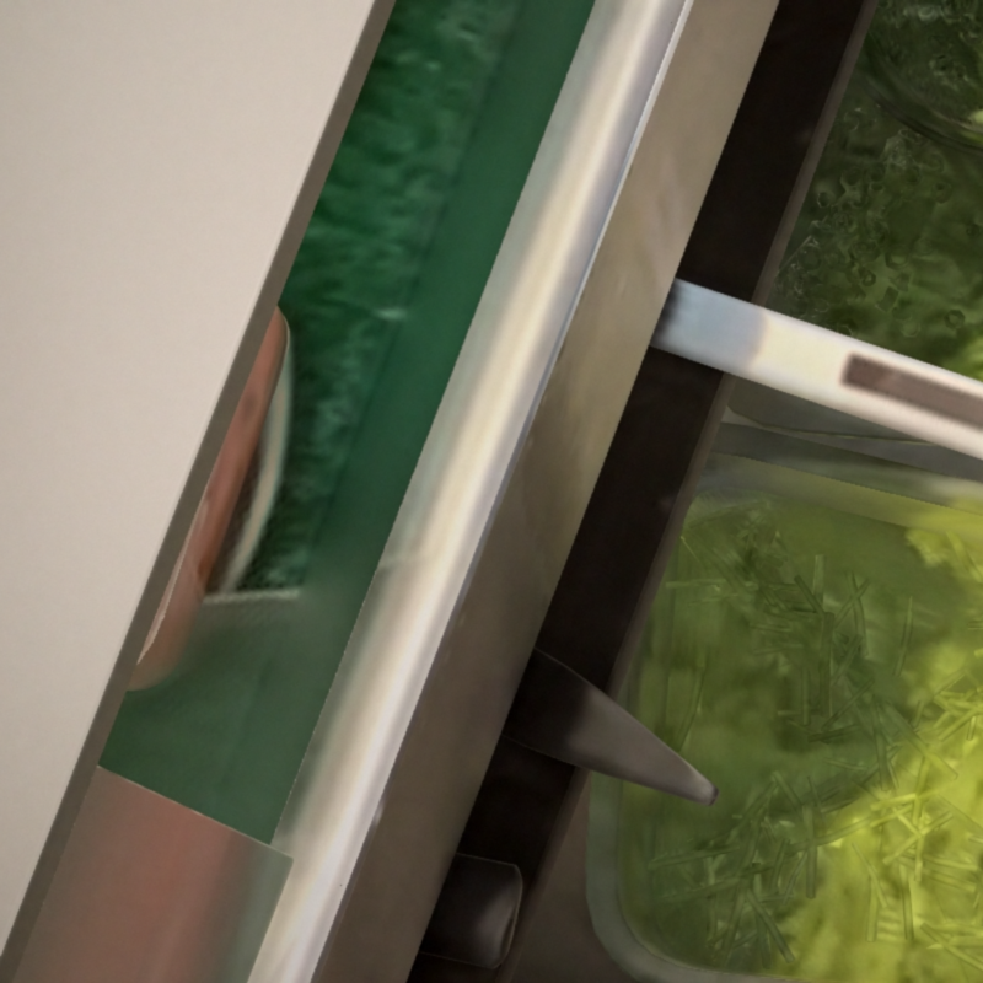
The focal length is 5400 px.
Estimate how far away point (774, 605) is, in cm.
176.6
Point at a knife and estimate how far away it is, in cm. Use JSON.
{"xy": [603, 746], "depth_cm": 154.9}
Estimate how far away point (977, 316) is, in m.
1.732
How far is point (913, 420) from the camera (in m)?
1.555
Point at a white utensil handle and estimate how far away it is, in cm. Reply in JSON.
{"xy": [822, 354], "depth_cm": 156.2}
